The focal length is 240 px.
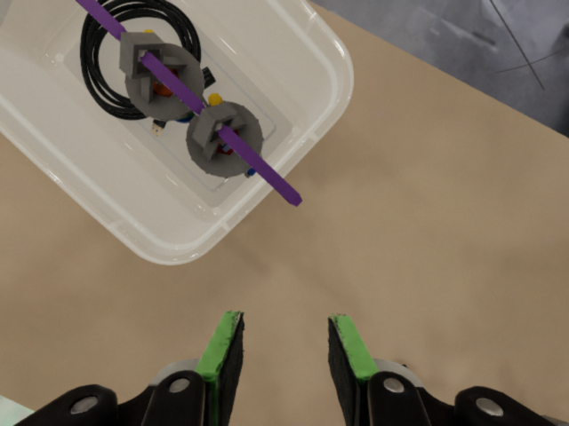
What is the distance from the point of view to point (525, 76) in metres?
1.136

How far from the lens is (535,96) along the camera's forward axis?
3.737 feet

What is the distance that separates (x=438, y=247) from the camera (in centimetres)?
29.7

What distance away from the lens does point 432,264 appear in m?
0.298

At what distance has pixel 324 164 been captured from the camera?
0.959 ft

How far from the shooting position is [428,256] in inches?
11.71

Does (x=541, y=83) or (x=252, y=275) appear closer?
(x=252, y=275)

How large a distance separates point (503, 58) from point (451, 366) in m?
1.471

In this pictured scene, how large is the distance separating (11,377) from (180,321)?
22.1cm

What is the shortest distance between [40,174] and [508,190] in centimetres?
56.1

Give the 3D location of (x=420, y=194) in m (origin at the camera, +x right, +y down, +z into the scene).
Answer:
(0.163, -0.022, 0.294)

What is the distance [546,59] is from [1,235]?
1.909 meters

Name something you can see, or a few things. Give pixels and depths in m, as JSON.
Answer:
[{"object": "rod", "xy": [280, 189], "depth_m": 0.164}, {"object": "black coiled cable", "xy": [130, 110], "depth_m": 0.269}]

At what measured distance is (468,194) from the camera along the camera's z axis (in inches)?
11.59

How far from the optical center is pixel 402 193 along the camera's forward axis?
0.964 ft

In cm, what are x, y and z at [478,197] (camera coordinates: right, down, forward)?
(23.4, -1.9, 29.4)

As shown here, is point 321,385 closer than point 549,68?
Yes
